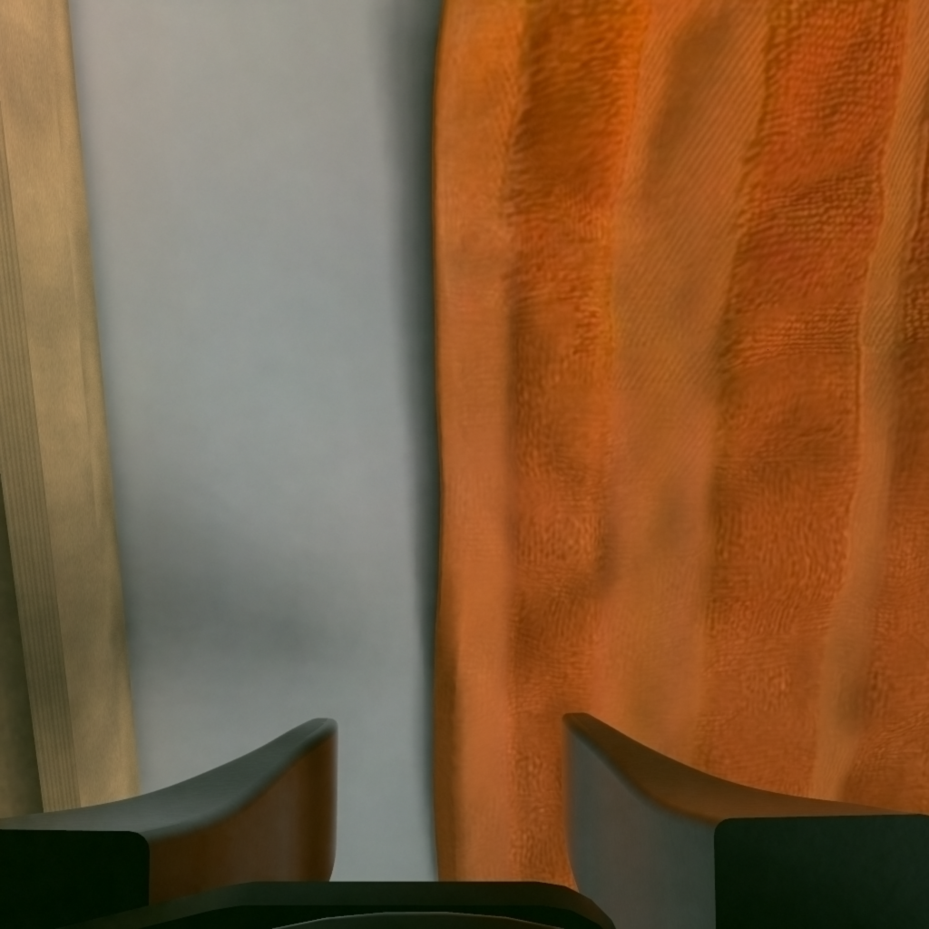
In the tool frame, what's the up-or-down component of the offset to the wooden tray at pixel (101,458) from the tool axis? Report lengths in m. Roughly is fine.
Up: 0.06m.
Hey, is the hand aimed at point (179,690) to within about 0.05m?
No.
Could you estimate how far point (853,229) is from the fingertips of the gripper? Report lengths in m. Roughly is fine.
0.14m.
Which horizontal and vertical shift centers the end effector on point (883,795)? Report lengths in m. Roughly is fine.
Right: 0.11m, down: 0.03m.
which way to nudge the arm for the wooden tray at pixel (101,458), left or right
Left.
